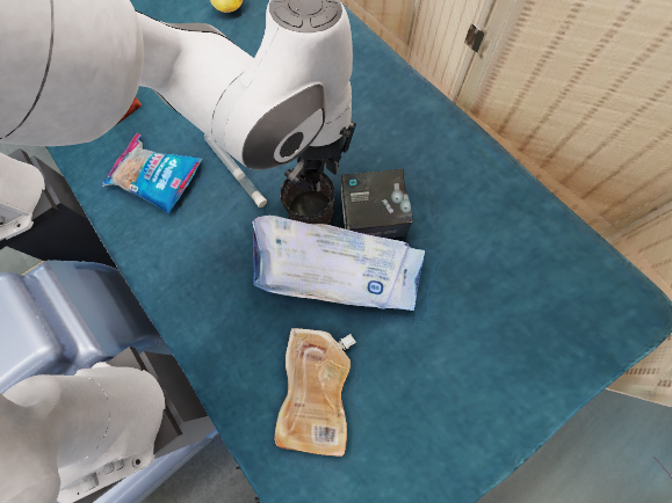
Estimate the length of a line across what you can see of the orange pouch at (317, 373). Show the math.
Actual size ≈ 18.3 cm
Edges: (308, 451), (323, 331)
Size in the image = √((323 - 308)² + (451 - 331)²) = 121 px
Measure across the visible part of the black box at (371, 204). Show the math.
Actual size ≈ 11.0 cm
Edges: (342, 208), (409, 201)
Size in the image = √((409 - 342)² + (208 - 201)²) = 67 px
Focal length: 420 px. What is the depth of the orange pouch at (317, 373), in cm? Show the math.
Distance = focal length × actual size / size in the image = 420 × 18.3 / 121 = 63.5 cm
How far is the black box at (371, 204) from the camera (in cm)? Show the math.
Distance = focal length × actual size / size in the image = 420 × 11.0 / 67 = 69.0 cm
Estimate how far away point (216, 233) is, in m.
0.785
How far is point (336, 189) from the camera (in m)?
0.788
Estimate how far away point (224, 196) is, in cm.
80.8
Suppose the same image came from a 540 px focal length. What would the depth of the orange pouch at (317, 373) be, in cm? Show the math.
Distance = focal length × actual size / size in the image = 540 × 18.3 / 121 = 81.7 cm
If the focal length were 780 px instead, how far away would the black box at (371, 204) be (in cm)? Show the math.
Distance = focal length × actual size / size in the image = 780 × 11.0 / 67 = 128.1 cm
